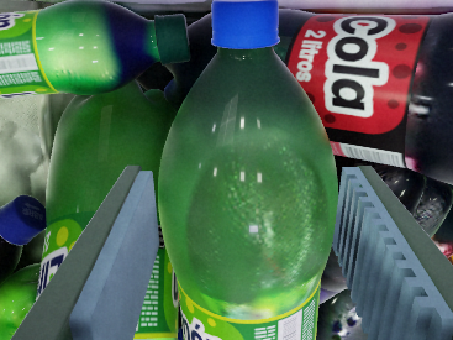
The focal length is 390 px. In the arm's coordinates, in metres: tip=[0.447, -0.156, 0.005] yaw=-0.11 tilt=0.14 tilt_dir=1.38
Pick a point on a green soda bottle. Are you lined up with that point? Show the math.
Green soda bottle: pixel (220, 223)
Spot straight below the gripper: (241, 140)
Error right in the image ≈ -0.009 m
Error up in the image ≈ -0.036 m
Image right, in the arm's axes = (cos(yaw), sin(yaw)) = (cos(-0.11), sin(-0.11)) = (0.994, -0.110)
Image up, in the arm's axes = (-sin(yaw), cos(yaw)) = (0.110, 0.994)
Move = error right × image right + error up × image up = -0.009 × (0.994, -0.110) + (-0.036) × (0.110, 0.994) = (-0.013, -0.035) m
Goal = tip + move = (0.447, -0.156) + (-0.013, -0.035) = (0.434, -0.191) m
Distance to move = √((-0.013)² + (-0.035)²) = 0.037 m
Lined up (within 0.02 m)? 0.037 ≥ 0.02, so no
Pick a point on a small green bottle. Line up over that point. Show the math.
Small green bottle: pixel (61, 47)
Spot straight below the gripper: (241, 140)
Error right in the image ≈ -0.100 m
Error up in the image ≈ 0.036 m
Image right, in the arm's axes = (cos(yaw), sin(yaw)) = (cos(-0.11), sin(-0.11)) = (0.994, -0.110)
Image up, in the arm's axes = (-sin(yaw), cos(yaw)) = (0.110, 0.994)
Move = error right × image right + error up × image up = -0.100 × (0.994, -0.110) + 0.036 × (0.110, 0.994) = (-0.095, 0.047) m
Goal = tip + move = (0.447, -0.156) + (-0.095, 0.047) = (0.352, -0.109) m
Distance to move = √((-0.095)² + 0.047²) = 0.106 m
Lined up before moving (within 0.02 m)? 0.106 ≥ 0.02, so no
